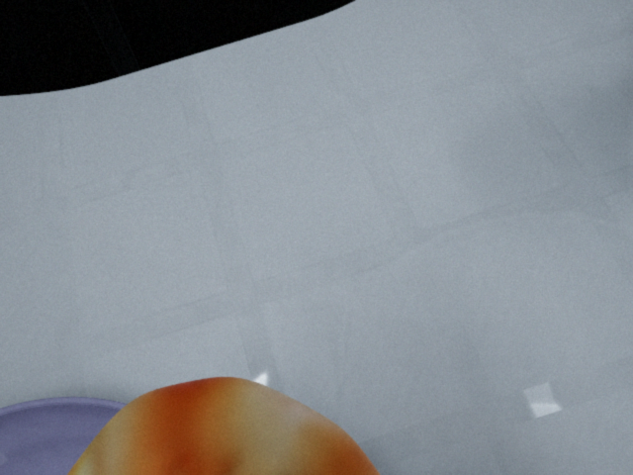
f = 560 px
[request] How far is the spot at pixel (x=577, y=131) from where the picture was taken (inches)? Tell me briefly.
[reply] Looks like 11.9 inches.
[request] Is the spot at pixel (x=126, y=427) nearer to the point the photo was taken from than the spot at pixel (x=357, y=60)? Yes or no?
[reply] Yes
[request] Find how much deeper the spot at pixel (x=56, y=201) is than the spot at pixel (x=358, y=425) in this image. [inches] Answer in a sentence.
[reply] The spot at pixel (x=56, y=201) is farther by 2.8 inches.
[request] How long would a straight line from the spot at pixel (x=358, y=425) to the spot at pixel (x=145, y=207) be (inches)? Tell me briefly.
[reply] Around 6.3 inches, point to point.
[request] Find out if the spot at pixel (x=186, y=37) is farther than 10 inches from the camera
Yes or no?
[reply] Yes
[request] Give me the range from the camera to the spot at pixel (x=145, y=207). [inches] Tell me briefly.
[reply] Around 12.0 inches.
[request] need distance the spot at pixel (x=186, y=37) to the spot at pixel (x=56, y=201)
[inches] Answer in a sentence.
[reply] It comes to 15.0 inches.
